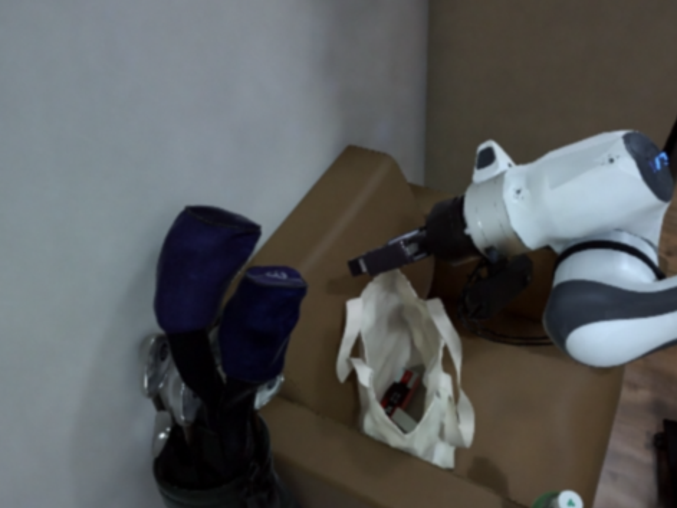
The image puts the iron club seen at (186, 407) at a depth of seventy-seven centimetres.
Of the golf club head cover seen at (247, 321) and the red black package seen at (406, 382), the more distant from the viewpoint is the red black package.
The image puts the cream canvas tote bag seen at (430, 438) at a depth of ninety-two centimetres.
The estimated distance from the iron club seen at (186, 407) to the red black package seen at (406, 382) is fifty-six centimetres.
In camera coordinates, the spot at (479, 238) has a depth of fifty-three centimetres.
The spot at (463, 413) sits one hundred five centimetres from the camera.
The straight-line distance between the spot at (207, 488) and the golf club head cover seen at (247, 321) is thirty-six centimetres.
